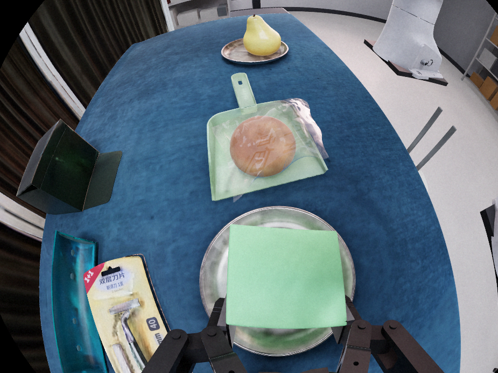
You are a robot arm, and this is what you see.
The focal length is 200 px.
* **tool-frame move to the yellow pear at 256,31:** 2.9cm left; 34.5cm up; 21.5cm forward
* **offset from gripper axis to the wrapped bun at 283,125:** 0.6cm right; 13.3cm up
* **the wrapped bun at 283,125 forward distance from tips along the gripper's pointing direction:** 8.3cm
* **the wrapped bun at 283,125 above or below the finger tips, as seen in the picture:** above
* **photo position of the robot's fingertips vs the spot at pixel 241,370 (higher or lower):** higher
